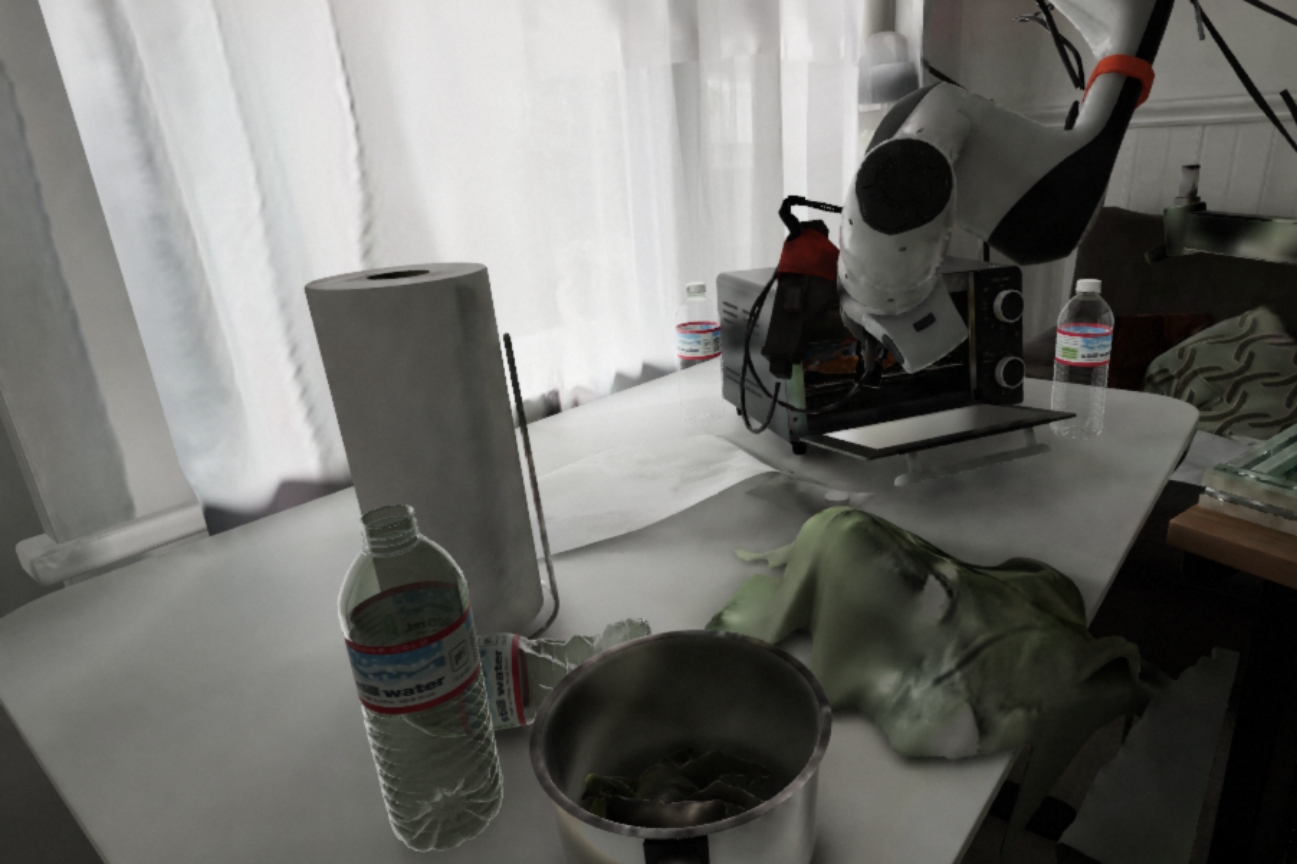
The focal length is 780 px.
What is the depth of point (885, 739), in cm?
49.7
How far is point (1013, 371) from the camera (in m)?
1.027
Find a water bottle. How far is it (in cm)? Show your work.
Position in the image: (449, 792)
Opposite edges: (385, 506), (448, 849)
Size in the image = √((448 - 385)² + (849 - 506)²) = 349 px
True size ≈ 19.1 cm
Depth = focal length · true size / size in the image = 780 · 19.1 / 349 = 42.7 cm
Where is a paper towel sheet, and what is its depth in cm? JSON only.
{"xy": [607, 495], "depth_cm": 84.9}
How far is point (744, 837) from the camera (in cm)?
34.6
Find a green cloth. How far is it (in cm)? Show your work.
Position in the image: (902, 639)
Opposite edges: (737, 591), (1207, 787)
Size in the image = √((1207 - 737)² + (787 - 591)²) = 509 px
True size ≈ 34.5 cm
Depth = focal length · true size / size in the image = 780 · 34.5 / 509 = 52.9 cm
